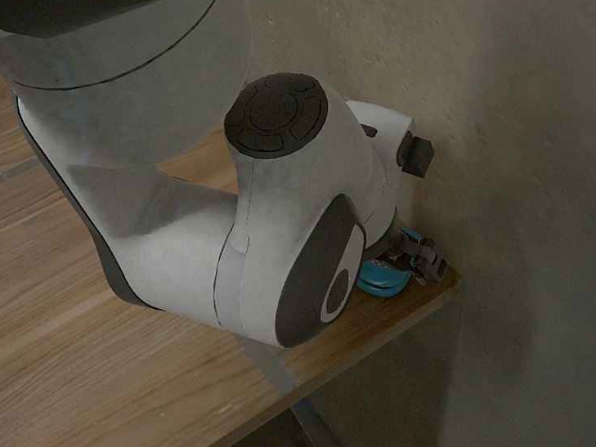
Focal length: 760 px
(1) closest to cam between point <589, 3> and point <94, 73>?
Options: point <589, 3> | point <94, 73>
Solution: point <94, 73>
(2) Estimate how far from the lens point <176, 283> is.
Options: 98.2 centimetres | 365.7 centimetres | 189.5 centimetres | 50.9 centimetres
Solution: 50.9 centimetres
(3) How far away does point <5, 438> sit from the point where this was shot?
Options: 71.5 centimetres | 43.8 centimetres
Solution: 71.5 centimetres
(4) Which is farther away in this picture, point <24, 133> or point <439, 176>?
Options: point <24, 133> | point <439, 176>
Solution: point <439, 176>
